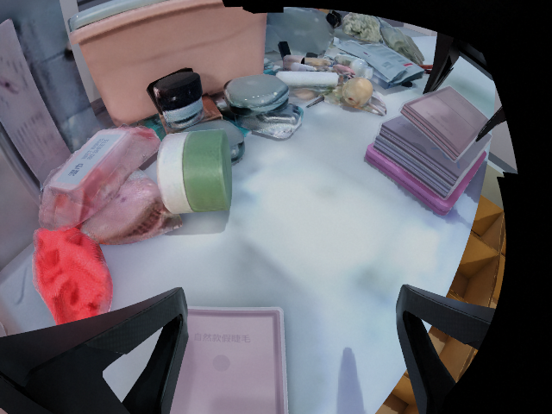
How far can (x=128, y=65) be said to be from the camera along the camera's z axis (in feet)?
0.845

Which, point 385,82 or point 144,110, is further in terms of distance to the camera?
point 385,82

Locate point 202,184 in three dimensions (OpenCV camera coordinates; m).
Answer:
(-0.050, -0.016, 0.170)

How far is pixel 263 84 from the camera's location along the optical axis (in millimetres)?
291

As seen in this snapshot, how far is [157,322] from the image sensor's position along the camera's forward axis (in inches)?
2.82

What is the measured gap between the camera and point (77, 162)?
210mm

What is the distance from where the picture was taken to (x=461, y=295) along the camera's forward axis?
30.9 centimetres

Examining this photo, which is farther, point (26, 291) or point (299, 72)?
point (299, 72)

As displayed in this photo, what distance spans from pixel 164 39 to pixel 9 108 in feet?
0.694

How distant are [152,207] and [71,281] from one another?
0.097 meters

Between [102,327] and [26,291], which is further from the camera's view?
[26,291]

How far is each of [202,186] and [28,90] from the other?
246mm

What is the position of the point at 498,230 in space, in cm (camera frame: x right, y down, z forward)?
(35.9, 3.8, 30.4)

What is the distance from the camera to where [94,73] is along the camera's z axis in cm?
23.7

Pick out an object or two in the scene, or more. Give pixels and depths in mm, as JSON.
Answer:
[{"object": "pink wipes pack", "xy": [109, 165], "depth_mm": 211}, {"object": "pink eyelash box", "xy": [435, 118], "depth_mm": 201}, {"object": "jar", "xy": [186, 107], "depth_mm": 258}, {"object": "flat rectangular pack", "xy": [440, 186], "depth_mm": 203}, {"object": "beige makeup sponge", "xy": [360, 95], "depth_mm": 315}]

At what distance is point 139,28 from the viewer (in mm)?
233

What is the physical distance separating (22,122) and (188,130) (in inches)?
8.25

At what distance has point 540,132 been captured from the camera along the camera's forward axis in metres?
0.010
